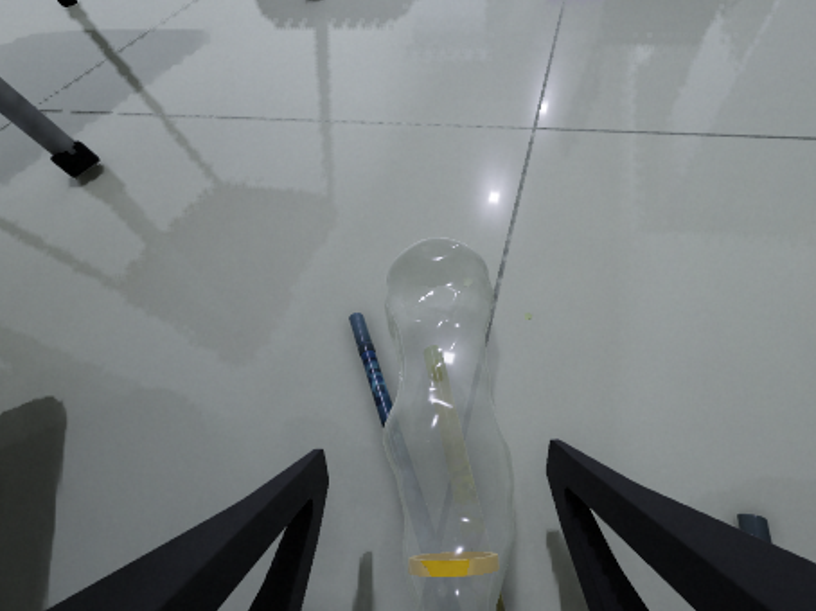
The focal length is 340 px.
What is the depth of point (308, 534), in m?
0.092
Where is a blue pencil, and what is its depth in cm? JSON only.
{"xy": [372, 374], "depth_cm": 17.0}
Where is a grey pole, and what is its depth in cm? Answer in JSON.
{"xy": [63, 148], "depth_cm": 29.4}
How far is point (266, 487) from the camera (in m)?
0.079
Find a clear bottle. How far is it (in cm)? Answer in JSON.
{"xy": [441, 387], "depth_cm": 12.2}
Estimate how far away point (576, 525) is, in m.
0.092
